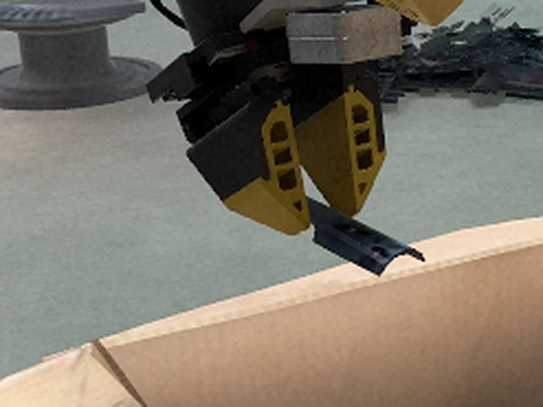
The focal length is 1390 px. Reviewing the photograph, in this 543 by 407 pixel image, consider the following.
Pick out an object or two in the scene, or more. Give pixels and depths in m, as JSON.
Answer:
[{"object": "housings", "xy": [414, 56], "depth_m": 1.662}, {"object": "housing", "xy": [357, 247], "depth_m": 0.674}]

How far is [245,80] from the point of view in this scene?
2.251 ft

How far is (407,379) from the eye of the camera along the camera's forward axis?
0.74 meters

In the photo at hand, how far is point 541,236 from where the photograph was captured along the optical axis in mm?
760

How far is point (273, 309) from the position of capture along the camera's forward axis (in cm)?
69.5

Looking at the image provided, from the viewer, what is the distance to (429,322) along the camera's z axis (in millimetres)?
737

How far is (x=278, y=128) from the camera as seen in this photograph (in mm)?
684
